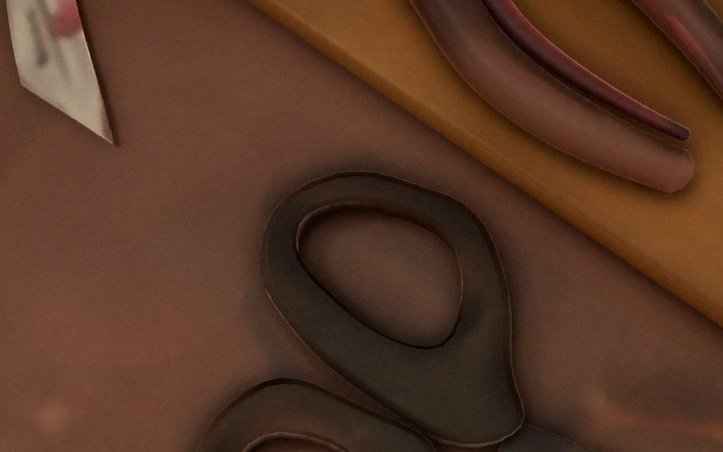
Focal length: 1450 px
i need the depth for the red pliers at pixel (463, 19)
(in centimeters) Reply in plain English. The distance from the camera to the red pliers at pixel (463, 19) is 31.7 centimetres.
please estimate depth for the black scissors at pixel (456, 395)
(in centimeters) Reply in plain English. Measured from the camera, the black scissors at pixel (456, 395) is 30.9 centimetres away.
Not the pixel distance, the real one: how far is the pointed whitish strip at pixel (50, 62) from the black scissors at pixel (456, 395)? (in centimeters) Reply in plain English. The estimated distance from the black scissors at pixel (456, 395) to the pointed whitish strip at pixel (50, 62) is 12.4 centimetres.
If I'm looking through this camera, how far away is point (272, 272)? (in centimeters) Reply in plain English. Measured from the camera, point (272, 272) is 31.8 centimetres away.
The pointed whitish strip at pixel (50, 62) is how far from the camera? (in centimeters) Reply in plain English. Seen from the camera, the pointed whitish strip at pixel (50, 62) lies at a depth of 34.2 centimetres.
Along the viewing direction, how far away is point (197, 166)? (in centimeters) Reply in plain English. In this image, the depth of point (197, 166) is roughly 33.5 centimetres.
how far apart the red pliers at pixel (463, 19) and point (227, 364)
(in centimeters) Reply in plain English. From the red pliers at pixel (463, 19) to point (227, 364) it is 9.2 centimetres.
